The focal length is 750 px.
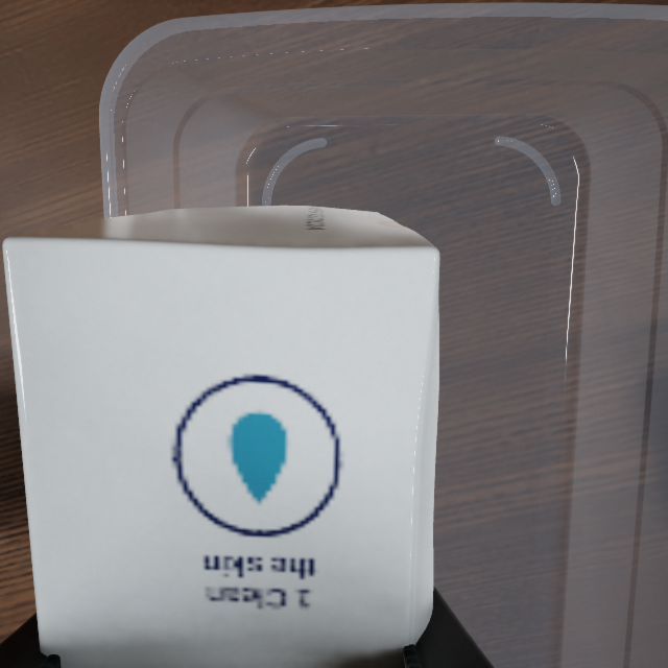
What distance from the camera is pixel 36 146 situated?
25.6 cm

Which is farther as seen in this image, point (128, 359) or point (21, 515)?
point (21, 515)

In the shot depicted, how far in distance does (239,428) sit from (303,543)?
0.041 feet

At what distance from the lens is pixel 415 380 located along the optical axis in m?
0.067

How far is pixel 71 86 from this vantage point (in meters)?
0.251

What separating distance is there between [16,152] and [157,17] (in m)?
0.067

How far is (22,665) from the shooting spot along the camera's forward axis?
0.232ft

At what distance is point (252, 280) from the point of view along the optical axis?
0.217 ft

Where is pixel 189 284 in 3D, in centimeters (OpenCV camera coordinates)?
(-1.3, -0.4, 6.6)

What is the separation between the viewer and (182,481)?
0.070 metres

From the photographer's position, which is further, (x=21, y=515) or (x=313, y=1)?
(x=21, y=515)

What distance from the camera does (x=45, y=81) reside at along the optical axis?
25.1cm

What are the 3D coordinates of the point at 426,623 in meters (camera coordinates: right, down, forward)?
(0.009, 0.030, 0.077)

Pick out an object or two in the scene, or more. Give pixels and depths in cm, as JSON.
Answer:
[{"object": "white box", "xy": [309, 408], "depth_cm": 6.8}]

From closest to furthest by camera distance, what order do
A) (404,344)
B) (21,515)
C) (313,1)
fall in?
(404,344)
(313,1)
(21,515)

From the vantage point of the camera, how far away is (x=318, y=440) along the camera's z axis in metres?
0.068
